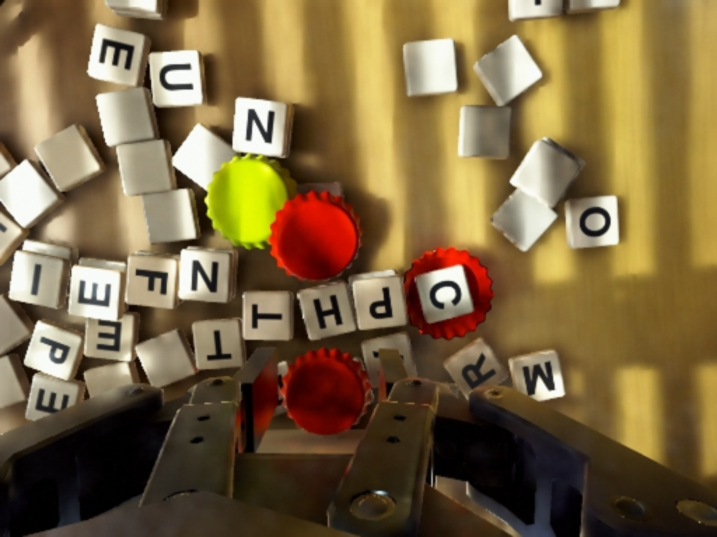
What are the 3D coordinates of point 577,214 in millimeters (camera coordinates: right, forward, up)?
(82, 161, 20)

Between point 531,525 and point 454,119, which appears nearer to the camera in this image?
point 531,525

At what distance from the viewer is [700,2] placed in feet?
0.519

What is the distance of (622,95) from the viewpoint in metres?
0.161

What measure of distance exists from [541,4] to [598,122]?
0.048 meters

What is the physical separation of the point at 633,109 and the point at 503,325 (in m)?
0.095

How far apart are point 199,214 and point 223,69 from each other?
55 millimetres

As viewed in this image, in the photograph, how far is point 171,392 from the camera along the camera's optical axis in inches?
6.66

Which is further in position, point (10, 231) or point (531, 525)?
point (10, 231)

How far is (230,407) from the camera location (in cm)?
8.8

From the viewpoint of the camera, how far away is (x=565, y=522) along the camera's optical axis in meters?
0.086

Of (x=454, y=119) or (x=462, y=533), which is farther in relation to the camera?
(x=454, y=119)

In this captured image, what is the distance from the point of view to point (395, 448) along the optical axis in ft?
0.234

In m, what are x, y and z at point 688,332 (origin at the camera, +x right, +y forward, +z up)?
(0.131, 0.169, -0.025)

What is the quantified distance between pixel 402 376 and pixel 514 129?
10.3cm

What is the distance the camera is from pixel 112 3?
0.148m

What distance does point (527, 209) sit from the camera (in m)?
0.160

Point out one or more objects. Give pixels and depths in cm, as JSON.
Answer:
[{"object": "red bottle cap", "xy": [318, 402], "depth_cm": 15.9}, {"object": "yellow bottle cap", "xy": [249, 214], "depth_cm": 15.3}, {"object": "small blank tile", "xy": [83, 161], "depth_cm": 15.7}]
